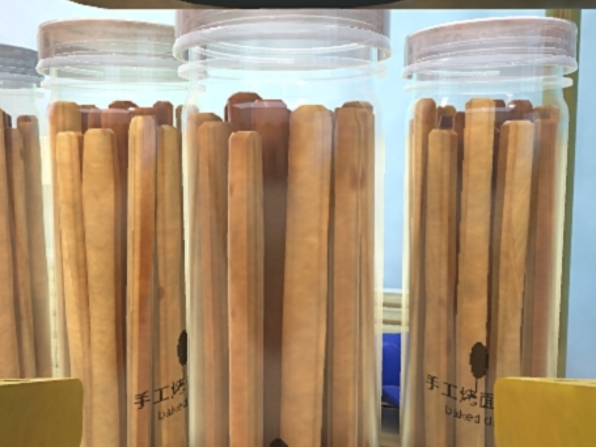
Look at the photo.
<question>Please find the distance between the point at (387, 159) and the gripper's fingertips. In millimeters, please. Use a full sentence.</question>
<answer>From the end effector fingertips to the point at (387, 159) it is 410 millimeters.</answer>
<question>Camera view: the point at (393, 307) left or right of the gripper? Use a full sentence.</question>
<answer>Compared with the jaws, the point at (393, 307) is off to the right.</answer>
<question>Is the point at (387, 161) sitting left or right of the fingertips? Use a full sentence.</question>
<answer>With respect to the fingers, the point at (387, 161) is located on the right.</answer>
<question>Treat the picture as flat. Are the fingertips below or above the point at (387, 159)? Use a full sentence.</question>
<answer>In the picture, the fingertips are below the point at (387, 159).</answer>
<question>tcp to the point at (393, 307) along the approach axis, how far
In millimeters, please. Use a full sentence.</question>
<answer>Looking down the gripper's axis, the fingertips are behind the point at (393, 307) by 340 millimeters.</answer>
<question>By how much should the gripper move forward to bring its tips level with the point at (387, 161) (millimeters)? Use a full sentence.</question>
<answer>Looking down the gripper's axis, the fingertips are behind the point at (387, 161) by 390 millimeters.</answer>
